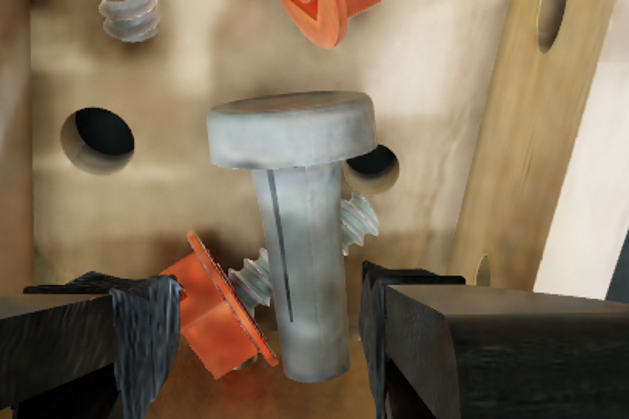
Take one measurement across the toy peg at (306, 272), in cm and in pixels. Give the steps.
Real span ≈ 5.7 cm
Endpoints: (288, 94), (317, 381)
Span in the image = √((317 − 288)² + (381 − 94)²) = 288 px
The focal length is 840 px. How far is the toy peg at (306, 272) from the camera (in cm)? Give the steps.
Distance = focal length × real span / span in the image = 840 × 5.7 / 288 = 16.6 cm
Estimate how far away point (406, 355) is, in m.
0.10
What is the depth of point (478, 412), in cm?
6.5
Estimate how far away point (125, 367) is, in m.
0.12
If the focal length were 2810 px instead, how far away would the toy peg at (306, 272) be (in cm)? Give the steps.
Distance = focal length × real span / span in the image = 2810 × 5.7 / 288 = 55.6 cm
